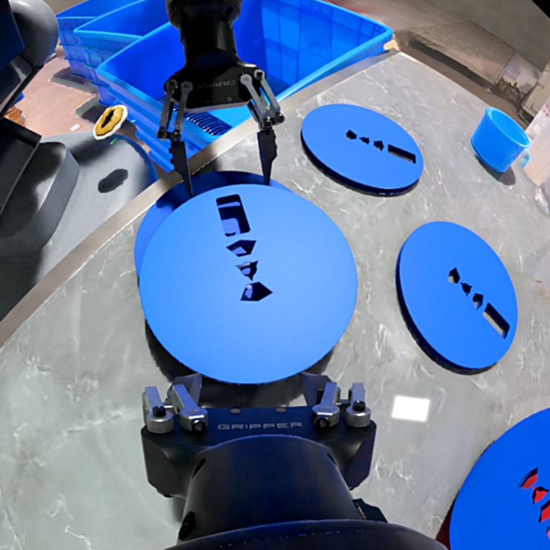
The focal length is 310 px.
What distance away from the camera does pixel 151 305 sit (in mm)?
226

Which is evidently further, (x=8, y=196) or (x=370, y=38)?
(x=370, y=38)

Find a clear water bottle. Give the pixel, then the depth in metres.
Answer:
(547, 193), 0.392 metres

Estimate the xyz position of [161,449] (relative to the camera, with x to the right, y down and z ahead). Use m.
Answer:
(-0.038, 0.061, 0.091)

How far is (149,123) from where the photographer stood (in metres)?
0.635

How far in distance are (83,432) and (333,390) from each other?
0.224 metres

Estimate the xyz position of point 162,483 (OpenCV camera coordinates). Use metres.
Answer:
(-0.040, 0.077, 0.092)

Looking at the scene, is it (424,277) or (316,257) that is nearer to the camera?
(316,257)

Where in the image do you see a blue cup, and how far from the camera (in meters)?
[488,139], 0.407 meters

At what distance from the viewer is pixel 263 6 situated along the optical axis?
2.387ft

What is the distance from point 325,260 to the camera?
0.255 m

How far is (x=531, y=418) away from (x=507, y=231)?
0.899 feet

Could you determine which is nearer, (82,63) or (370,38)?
(370,38)

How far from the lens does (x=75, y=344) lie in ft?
0.809

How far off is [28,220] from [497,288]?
0.685 meters

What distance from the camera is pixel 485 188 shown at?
1.341ft

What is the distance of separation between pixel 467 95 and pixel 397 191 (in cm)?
47.9

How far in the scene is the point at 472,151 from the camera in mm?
449

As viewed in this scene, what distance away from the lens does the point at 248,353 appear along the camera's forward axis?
0.714 feet
